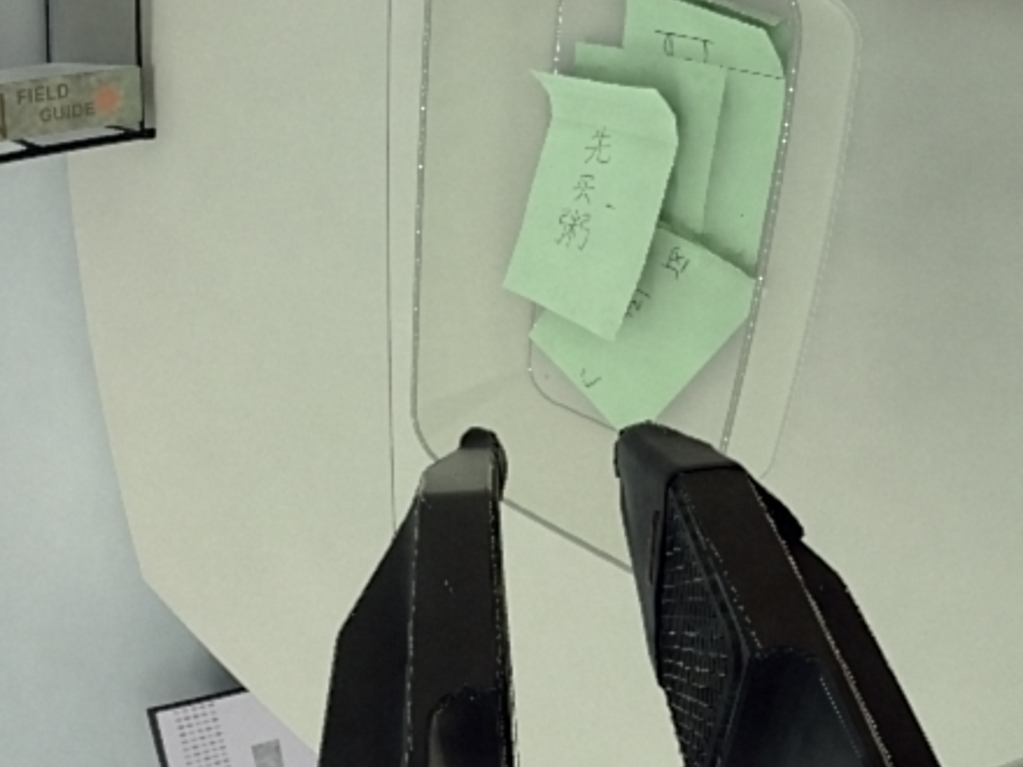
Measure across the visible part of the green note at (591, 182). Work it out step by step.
Real size ≈ 6.8 cm
Edges: (570, 319), (607, 84)
Apparent size = √((607 - 570)² + (319 - 84)²) = 238 px
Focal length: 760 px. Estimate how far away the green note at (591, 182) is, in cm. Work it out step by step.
Depth = focal length · real size / apparent size = 760 · 6.8 / 238 = 21.7 cm
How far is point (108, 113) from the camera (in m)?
0.40
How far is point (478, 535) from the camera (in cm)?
6.9
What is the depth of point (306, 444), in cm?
39.6
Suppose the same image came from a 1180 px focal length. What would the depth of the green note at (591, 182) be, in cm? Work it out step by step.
Depth = focal length · real size / apparent size = 1180 · 6.8 / 238 = 33.7 cm
